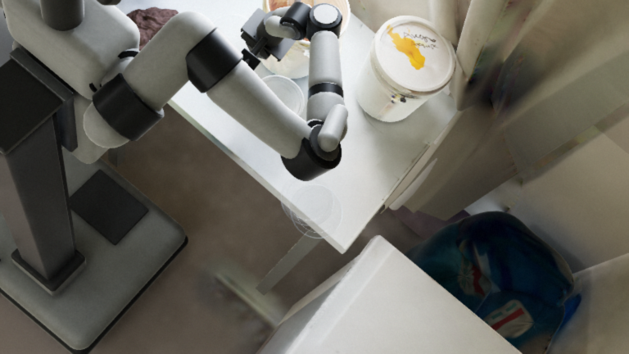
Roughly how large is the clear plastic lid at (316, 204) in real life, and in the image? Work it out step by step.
True size ≈ 12.4 cm
Edges: (316, 184), (316, 238)
Apparent size = 238 - 184 = 54 px
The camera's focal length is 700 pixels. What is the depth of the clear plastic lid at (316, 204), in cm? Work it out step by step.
Depth = focal length * true size / apparent size = 700 * 12.4 / 54 = 160.7 cm
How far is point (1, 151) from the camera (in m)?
1.07
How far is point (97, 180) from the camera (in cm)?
212.6
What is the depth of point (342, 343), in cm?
149.8
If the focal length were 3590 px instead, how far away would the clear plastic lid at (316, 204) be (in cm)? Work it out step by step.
Depth = focal length * true size / apparent size = 3590 * 12.4 / 54 = 824.4 cm
